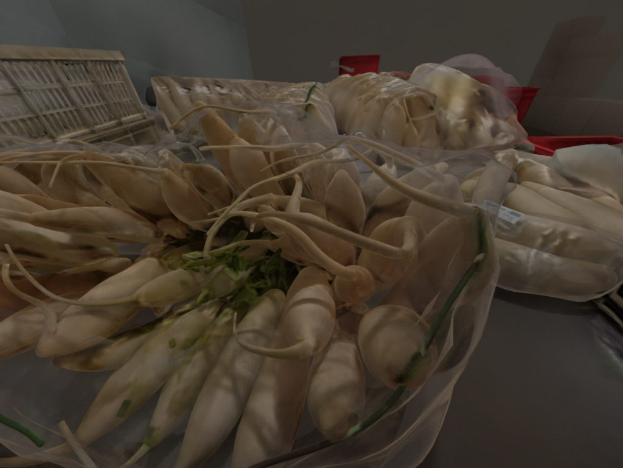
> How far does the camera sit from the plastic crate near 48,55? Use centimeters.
47.8
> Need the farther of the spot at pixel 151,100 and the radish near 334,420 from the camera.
spot at pixel 151,100
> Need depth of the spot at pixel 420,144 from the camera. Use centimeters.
58.1
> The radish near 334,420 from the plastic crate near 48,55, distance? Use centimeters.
86.3
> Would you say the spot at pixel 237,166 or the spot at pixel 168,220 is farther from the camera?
spot at pixel 168,220
